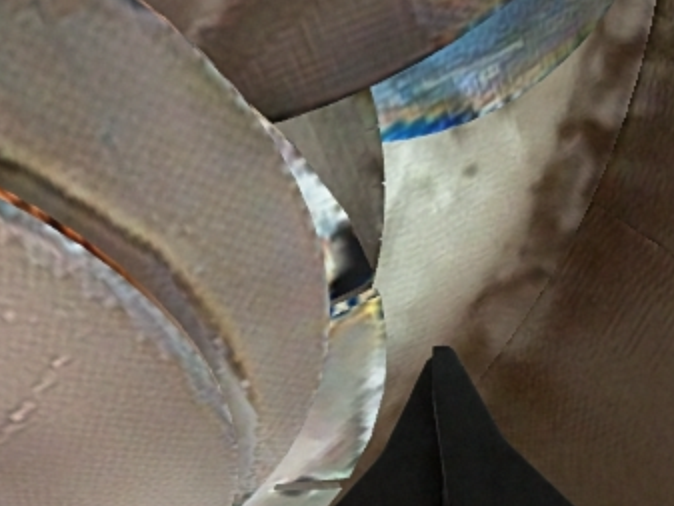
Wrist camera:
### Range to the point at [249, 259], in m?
~0.068 metres

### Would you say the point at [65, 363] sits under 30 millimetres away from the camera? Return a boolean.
false

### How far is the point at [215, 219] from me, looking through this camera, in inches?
~2.5 inches

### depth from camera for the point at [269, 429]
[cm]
~8.5 centimetres

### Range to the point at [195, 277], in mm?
~66 millimetres

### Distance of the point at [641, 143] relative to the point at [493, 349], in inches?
~2.0 inches

